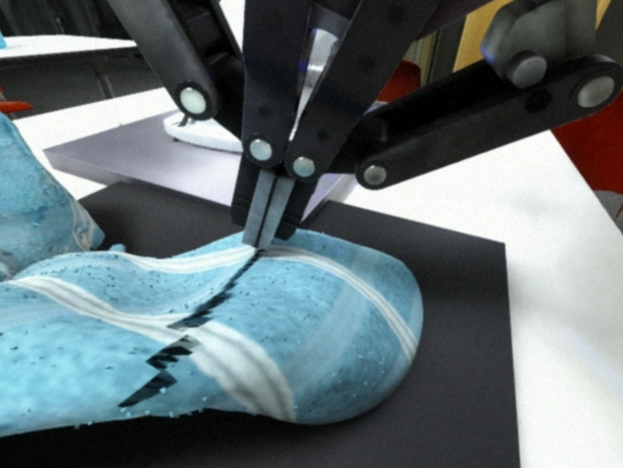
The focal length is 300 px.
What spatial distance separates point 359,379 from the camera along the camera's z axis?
0.085 metres

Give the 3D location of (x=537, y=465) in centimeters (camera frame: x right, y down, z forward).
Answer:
(7.3, 7.4, 9.2)

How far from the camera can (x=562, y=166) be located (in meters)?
0.275

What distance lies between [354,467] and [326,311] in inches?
1.82

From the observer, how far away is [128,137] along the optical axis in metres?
0.282

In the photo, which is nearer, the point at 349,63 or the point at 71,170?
the point at 349,63

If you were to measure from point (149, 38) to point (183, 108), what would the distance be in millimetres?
15

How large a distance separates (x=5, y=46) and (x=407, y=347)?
1.634 metres

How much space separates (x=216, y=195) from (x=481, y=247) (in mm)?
166

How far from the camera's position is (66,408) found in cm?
5.2

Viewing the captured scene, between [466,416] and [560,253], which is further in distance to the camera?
[560,253]

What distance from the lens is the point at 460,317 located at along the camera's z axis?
12.6cm

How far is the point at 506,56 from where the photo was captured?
0.063 metres

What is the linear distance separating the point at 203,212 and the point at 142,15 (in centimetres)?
14.1

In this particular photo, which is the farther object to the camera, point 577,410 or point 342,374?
point 577,410

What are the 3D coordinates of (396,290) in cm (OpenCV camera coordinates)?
(3.7, 2.5, 12.7)

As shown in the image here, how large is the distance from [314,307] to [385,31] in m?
0.066

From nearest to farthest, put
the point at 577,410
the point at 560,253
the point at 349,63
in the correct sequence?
1. the point at 349,63
2. the point at 577,410
3. the point at 560,253

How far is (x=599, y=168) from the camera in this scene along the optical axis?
0.723m

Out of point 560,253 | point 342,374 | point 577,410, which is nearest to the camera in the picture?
point 342,374

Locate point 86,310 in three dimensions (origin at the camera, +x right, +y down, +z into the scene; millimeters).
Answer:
(-53, 18, 72)

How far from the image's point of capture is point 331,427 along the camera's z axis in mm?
93

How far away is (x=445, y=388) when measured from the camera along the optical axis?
0.102m
